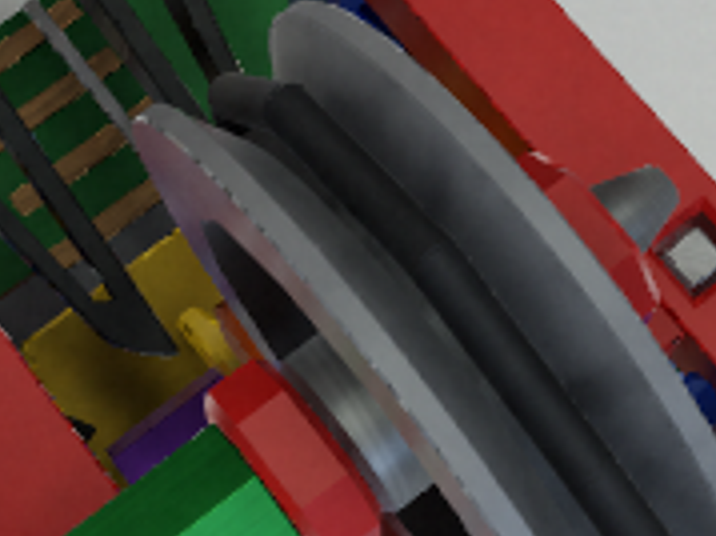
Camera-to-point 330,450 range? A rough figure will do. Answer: 16 centimeters.
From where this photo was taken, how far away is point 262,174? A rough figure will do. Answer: 15 centimeters.
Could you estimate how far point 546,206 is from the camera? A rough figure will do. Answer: 14 centimeters.
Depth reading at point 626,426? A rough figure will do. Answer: 15 centimeters.
